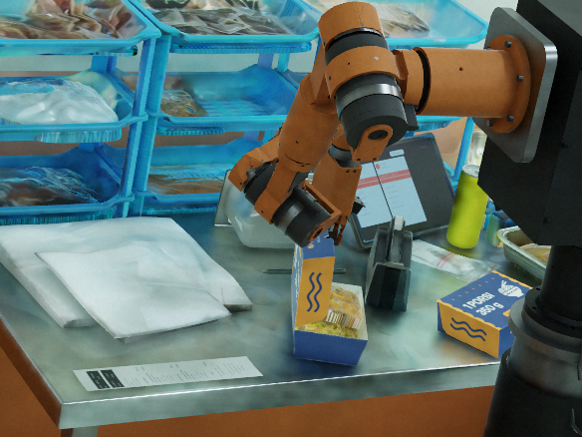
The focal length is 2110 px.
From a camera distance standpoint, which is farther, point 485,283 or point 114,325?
point 485,283

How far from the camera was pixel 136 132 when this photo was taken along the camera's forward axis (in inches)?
127.06

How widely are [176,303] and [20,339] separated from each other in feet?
0.82

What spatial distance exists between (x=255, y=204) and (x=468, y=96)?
0.42 metres

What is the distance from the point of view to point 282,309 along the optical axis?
312.8 centimetres

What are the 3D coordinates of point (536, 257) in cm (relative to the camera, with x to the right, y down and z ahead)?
(39.0, 6.3, 335.6)

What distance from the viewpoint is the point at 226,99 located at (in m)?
3.49

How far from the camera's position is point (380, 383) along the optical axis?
3.01 meters

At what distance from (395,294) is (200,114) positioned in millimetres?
471

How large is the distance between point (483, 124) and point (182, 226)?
0.83 m

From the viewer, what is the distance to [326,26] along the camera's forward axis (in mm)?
2506

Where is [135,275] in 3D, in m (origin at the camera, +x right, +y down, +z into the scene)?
(-0.227, 0.084, 3.083)

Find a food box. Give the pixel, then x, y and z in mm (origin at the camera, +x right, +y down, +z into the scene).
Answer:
[308,283], at (24, 91, 2941)

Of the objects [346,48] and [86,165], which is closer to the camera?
[346,48]

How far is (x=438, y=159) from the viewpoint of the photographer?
3.53 metres

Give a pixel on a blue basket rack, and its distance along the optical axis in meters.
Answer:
(126, 17), 3.242 meters

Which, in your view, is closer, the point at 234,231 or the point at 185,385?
the point at 185,385

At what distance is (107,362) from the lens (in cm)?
288.9

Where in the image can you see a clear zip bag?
(422, 255)

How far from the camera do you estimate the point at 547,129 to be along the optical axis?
8.377 ft
